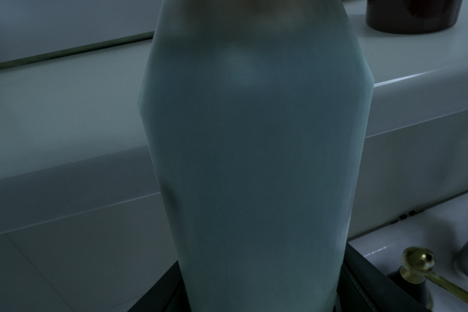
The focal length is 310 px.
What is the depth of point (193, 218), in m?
0.050
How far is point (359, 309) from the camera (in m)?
0.064
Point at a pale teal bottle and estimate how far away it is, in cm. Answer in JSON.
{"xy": [296, 74], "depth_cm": 4.1}
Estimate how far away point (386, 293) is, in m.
0.063
